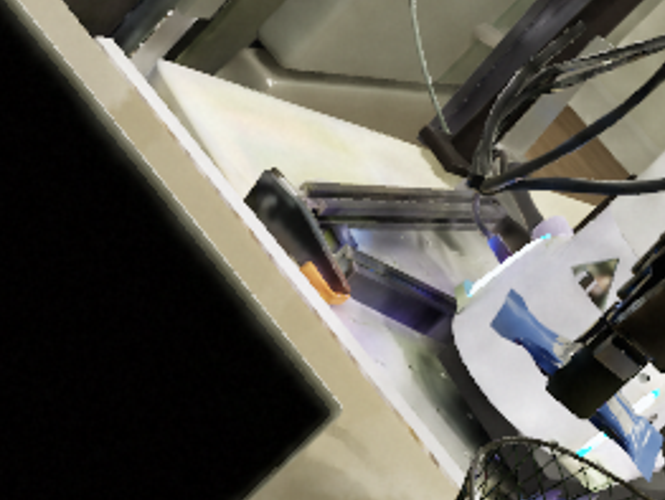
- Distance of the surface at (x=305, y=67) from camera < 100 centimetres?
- No
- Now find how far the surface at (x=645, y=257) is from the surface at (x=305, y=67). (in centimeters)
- 137 centimetres
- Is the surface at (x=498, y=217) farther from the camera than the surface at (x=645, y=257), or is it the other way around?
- The surface at (x=498, y=217)
